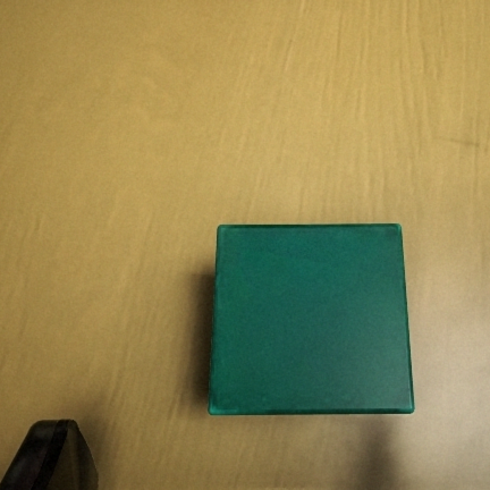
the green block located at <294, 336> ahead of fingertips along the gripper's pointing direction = 0.020 m
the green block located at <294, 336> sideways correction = Left 0.004 m
